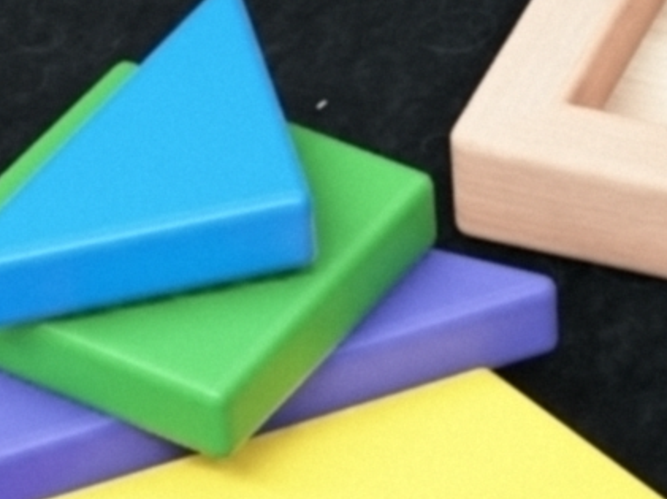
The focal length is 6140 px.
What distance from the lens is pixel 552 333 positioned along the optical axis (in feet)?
1.854

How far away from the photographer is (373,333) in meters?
0.558

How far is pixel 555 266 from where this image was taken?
60.2cm

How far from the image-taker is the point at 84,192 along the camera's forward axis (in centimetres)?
54.8

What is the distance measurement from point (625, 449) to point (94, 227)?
6.5 centimetres

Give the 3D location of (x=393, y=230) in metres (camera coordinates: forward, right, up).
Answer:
(0.558, 0.005, 0.002)

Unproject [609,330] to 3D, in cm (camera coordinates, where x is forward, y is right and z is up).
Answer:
(59.4, 2.7, -0.8)

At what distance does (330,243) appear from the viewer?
555 millimetres

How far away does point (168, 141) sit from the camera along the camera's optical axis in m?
0.553

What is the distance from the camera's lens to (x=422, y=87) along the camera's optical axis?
624 millimetres

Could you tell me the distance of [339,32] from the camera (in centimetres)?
63.2

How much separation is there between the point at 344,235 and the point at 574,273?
51mm

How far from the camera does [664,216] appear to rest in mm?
593

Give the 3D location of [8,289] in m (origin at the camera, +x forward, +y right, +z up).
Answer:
(0.544, -0.029, -0.004)
